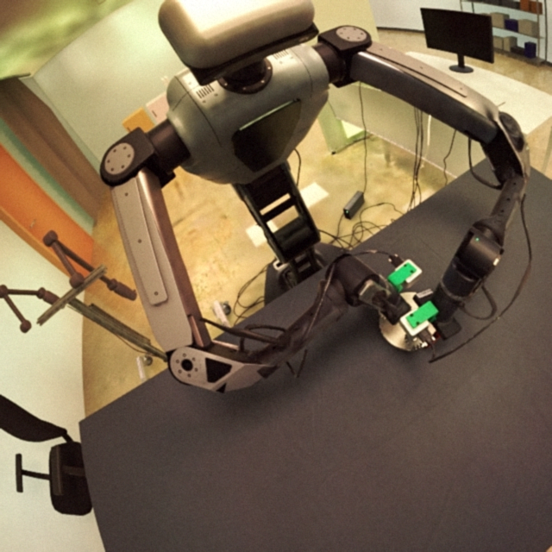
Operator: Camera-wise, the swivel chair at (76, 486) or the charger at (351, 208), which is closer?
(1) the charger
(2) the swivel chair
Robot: (2) the swivel chair
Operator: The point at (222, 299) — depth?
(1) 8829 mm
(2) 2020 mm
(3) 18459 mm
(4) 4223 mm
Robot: (2) 2020 mm
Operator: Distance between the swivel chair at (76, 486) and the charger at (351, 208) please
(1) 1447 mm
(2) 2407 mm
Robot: (2) 2407 mm
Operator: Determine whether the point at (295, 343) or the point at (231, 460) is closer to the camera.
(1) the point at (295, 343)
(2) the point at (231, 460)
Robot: (1) the point at (295, 343)
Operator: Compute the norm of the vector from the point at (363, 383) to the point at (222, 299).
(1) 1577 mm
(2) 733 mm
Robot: (1) 1577 mm
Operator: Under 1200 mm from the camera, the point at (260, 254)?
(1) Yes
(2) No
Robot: (2) No
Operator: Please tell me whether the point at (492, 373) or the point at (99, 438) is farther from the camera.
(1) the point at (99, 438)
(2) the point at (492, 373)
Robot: (1) the point at (99, 438)
